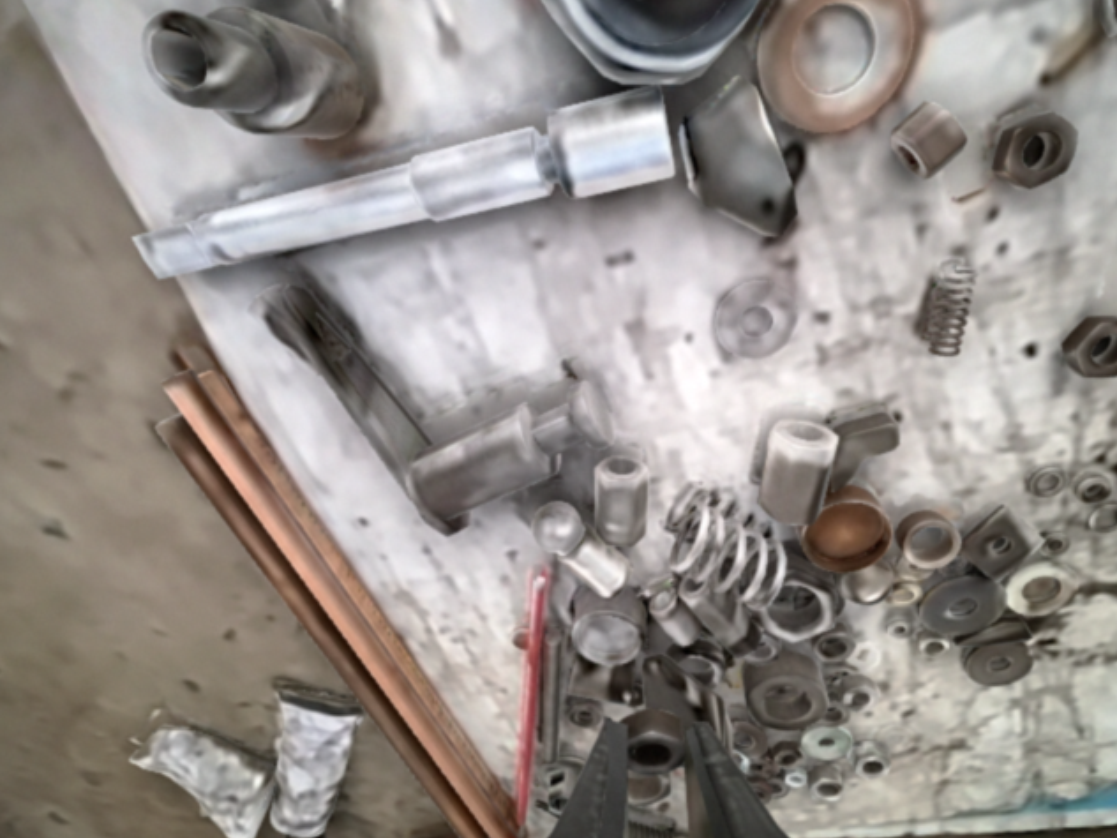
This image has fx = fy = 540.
Am I right that the stepped metal tube at (307,80) is wider than 10 mm?
A. No B. Yes
B
which is nearer, the round-headed silver cylinder or the crumpled tube at (309,785)
A. the crumpled tube B. the round-headed silver cylinder
B
